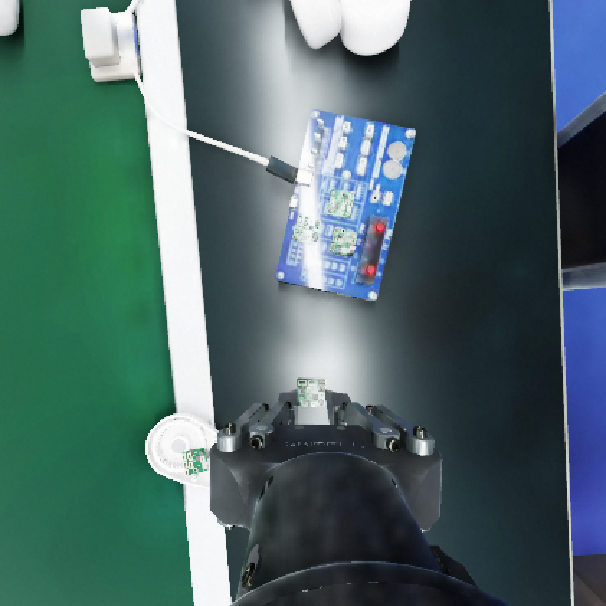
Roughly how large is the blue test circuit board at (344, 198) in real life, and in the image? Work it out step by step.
True size ~ 16.6 cm
Endpoints: (324, 290), (363, 119)
Size in pixels = sqrt((363 - 324)**2 + (290 - 119)**2) = 175 px
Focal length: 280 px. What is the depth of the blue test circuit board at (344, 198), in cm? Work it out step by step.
Distance from the camera = focal length * true size / size in pixels = 280 * 16.6 / 175 = 26.6 cm
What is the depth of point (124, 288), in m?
0.29
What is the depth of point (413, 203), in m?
0.28
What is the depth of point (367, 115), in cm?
28.0
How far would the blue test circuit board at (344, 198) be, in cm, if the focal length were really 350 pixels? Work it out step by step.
Distance from the camera = focal length * true size / size in pixels = 350 * 16.6 / 175 = 33.2 cm
